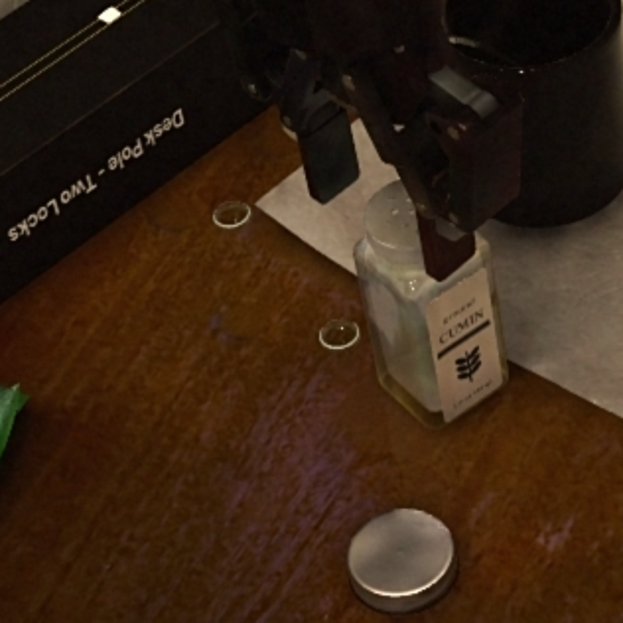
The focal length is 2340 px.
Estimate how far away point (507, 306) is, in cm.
101.0
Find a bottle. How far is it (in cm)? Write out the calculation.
Position in the image: (422, 326)
Opposite edges: (370, 337), (500, 315)
Span in the image = √((500 − 370)² + (337 − 315)²) = 132 px
Physical span ≈ 5.5 cm
Distance = focal length × physical span / span in the image = 2340 × 5.5 / 132 = 97.5 cm
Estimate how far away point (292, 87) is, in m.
0.867
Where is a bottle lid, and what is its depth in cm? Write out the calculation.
Position in the image: (391, 558)
Opposite edges: (347, 562), (458, 562)
Span in the image = 458 − 347 = 111 px
Physical span ≈ 4.3 cm
Distance = focal length × physical span / span in the image = 2340 × 4.3 / 111 = 90.6 cm
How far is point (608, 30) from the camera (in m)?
0.987
